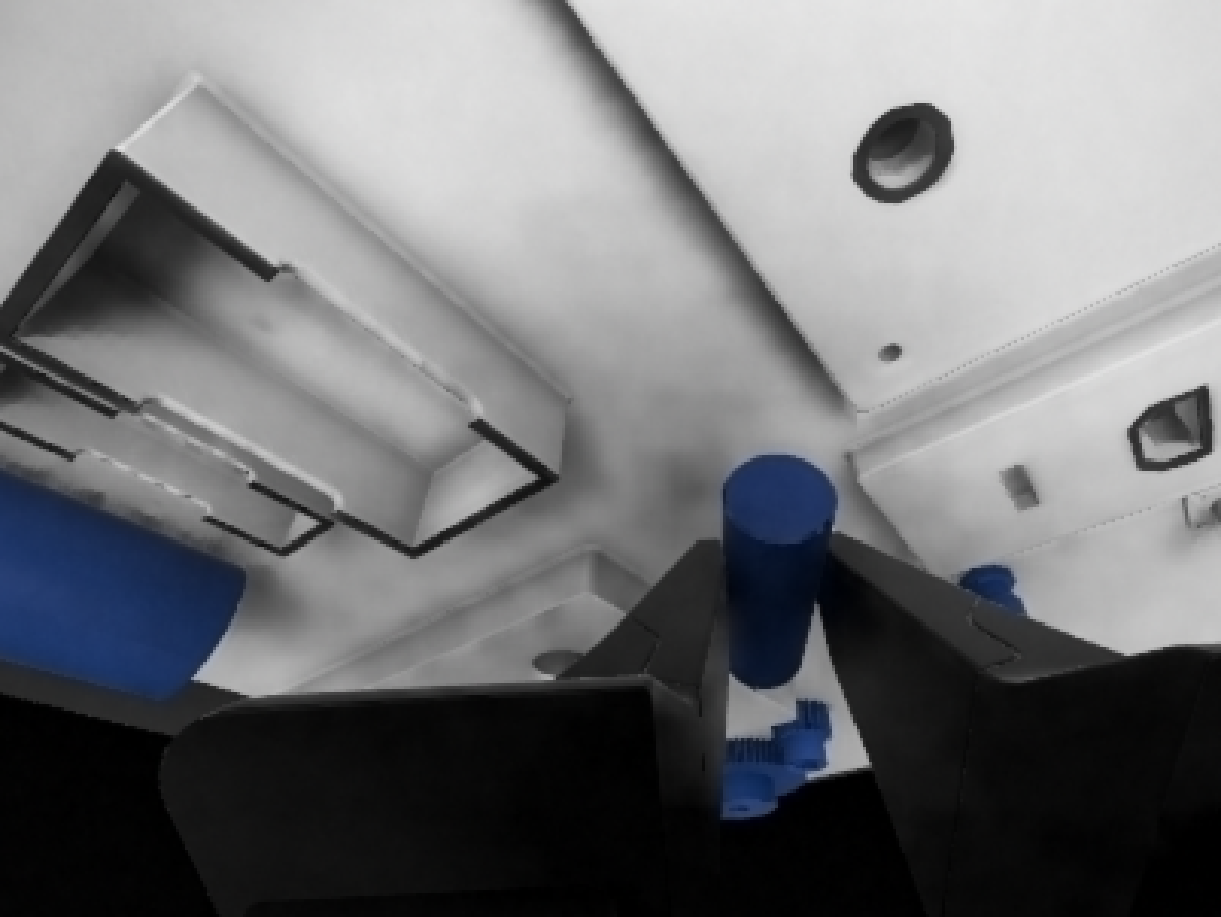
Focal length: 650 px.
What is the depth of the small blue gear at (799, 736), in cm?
23.8
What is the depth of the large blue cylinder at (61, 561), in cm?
12.2
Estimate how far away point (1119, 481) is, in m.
0.14
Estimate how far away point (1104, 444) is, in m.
0.13
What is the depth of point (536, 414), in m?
0.11
